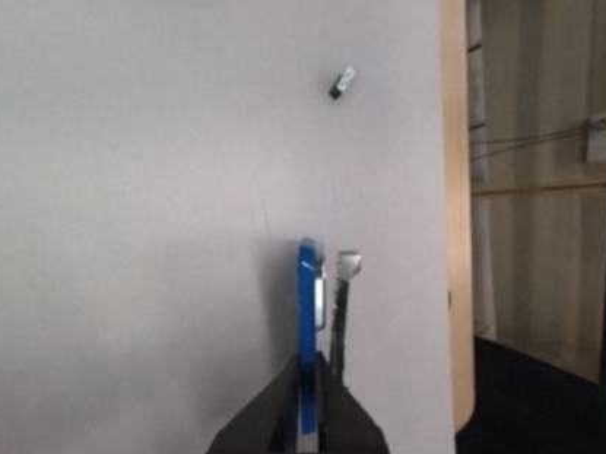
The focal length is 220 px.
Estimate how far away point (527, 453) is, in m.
0.965
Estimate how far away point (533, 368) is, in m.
0.945
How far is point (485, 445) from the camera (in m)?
1.022
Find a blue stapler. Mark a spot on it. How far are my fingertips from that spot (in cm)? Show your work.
Where the fingertips would meet: at (308, 371), depth: about 15.3 cm
Blue stapler: at (308, 318), depth: about 13.3 cm
Ahead = object depth - fingertip depth = 13.3 - 15.3 = -2.0 cm
Right of the fingertips: about 0.1 cm
Down from the fingertips: about -4.4 cm
Straight-line distance = sqrt(ahead^2 + right^2 + down^2) = sqrt((-2.0)^2 + 0.1^2 + (-4.4)^2) = 4.8 cm
